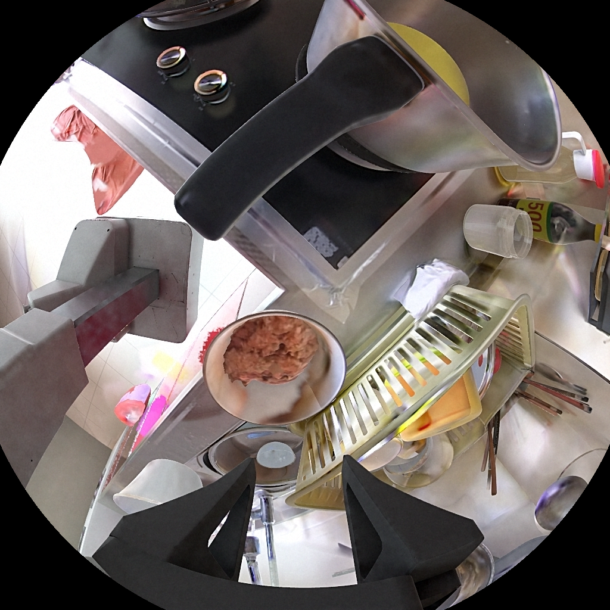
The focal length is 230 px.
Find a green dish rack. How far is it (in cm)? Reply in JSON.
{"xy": [439, 385], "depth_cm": 21.0}
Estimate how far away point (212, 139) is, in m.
0.230
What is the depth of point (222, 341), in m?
0.302
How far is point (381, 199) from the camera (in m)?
0.295
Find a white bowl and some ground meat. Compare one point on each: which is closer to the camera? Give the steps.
White bowl: pixel (252, 397), depth ≈ 35.1 cm
Ground meat: pixel (254, 346), depth ≈ 31.4 cm
Depths: 31.4 < 35.1
Closer: ground meat
